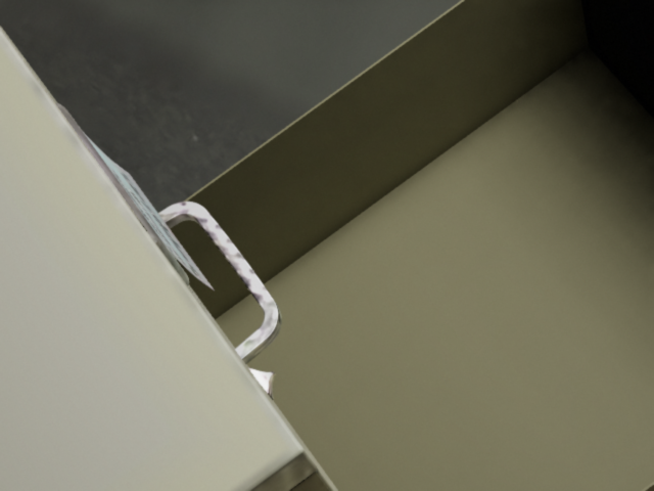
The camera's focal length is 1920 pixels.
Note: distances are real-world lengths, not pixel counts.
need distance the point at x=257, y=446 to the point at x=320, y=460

about 0.66 meters

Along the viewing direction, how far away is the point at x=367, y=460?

about 1.32 meters

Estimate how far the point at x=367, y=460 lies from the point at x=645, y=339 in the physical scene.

about 0.21 meters

